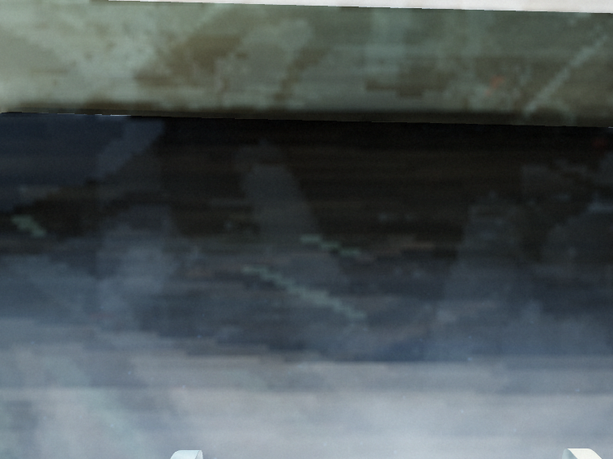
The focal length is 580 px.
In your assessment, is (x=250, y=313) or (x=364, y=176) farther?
(x=364, y=176)

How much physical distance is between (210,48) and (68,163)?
104 mm

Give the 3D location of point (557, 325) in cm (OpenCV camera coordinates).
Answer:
(11.9, 4.5, 27.3)

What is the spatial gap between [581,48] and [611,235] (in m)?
0.10

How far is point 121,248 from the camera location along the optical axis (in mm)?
293

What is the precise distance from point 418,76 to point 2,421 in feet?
0.83

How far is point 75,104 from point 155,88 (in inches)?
2.14

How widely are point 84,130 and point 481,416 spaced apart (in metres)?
0.25

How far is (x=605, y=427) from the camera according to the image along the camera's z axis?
0.848ft

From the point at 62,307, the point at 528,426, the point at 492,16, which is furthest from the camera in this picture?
the point at 62,307

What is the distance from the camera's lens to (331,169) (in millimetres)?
302

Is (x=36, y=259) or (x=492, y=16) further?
(x=36, y=259)

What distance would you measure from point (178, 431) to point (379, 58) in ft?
0.64

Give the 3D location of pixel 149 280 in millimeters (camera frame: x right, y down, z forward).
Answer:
(-77, 25, 287)

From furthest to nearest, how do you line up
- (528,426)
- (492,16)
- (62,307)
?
(62,307) > (528,426) > (492,16)

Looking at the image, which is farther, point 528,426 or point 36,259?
point 36,259

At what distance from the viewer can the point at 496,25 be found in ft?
0.80

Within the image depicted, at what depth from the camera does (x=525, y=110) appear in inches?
12.25

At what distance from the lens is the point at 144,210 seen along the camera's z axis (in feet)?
0.98

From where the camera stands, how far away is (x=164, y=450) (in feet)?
0.86

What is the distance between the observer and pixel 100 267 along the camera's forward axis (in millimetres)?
290

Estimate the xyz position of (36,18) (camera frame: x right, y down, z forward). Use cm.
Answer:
(-11.9, -9.4, 25.4)

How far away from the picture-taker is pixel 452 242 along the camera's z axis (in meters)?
0.29
